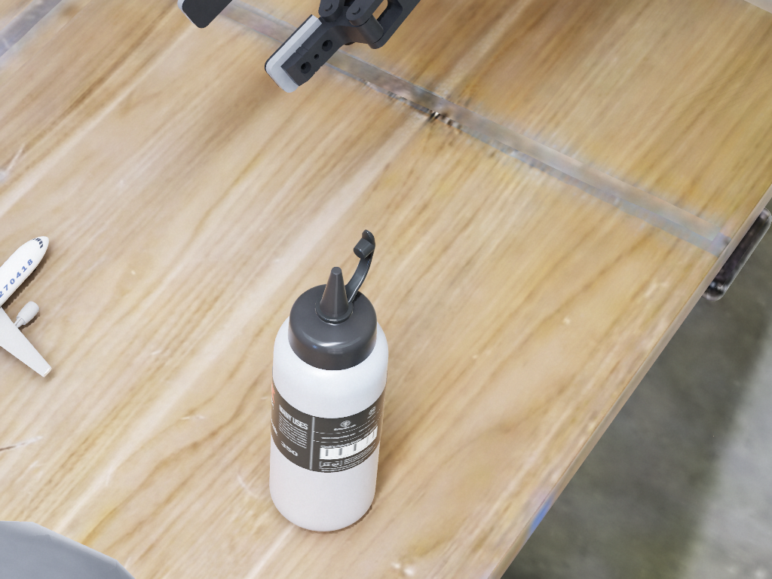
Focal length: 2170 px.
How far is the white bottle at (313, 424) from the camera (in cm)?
118.2
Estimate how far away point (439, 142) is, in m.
1.429
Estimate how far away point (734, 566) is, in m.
1.958
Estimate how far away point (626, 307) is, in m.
1.349
